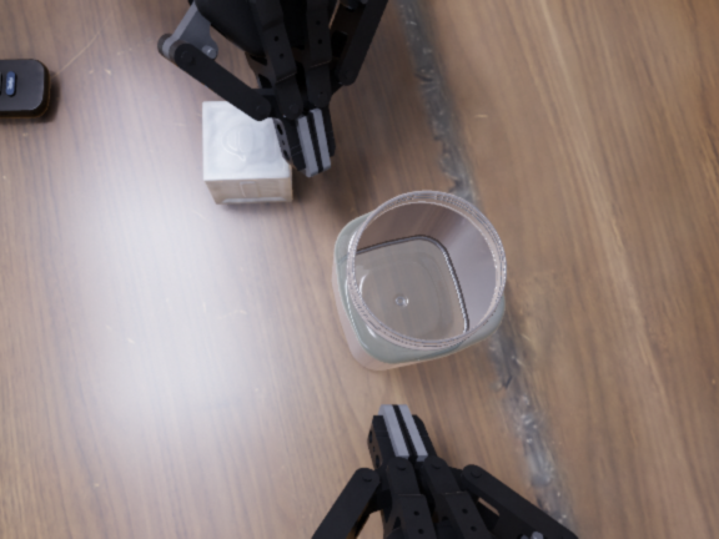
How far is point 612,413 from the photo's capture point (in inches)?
18.39

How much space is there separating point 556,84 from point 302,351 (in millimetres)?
267

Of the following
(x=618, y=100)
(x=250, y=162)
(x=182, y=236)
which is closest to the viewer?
(x=250, y=162)

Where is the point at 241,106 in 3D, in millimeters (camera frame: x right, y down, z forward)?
(-59, -81, 343)

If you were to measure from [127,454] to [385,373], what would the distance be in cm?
17.6

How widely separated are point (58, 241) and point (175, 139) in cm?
10.8

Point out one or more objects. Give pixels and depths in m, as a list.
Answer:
- clear plastic jar (386, 287): 0.469 m

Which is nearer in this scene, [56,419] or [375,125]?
[56,419]

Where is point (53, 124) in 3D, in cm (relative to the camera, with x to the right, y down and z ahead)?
(-21.8, -10.3, 48.2)

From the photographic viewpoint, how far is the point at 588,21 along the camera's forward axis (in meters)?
0.521

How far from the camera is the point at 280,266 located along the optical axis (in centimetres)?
47.2

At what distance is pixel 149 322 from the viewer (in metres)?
0.459

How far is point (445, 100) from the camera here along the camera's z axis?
1.649 ft

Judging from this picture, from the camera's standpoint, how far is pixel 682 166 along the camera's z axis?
0.504m

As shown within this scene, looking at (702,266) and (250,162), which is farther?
(702,266)

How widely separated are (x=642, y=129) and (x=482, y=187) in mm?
126

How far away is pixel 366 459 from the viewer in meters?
0.452

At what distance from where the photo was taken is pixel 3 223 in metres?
0.466
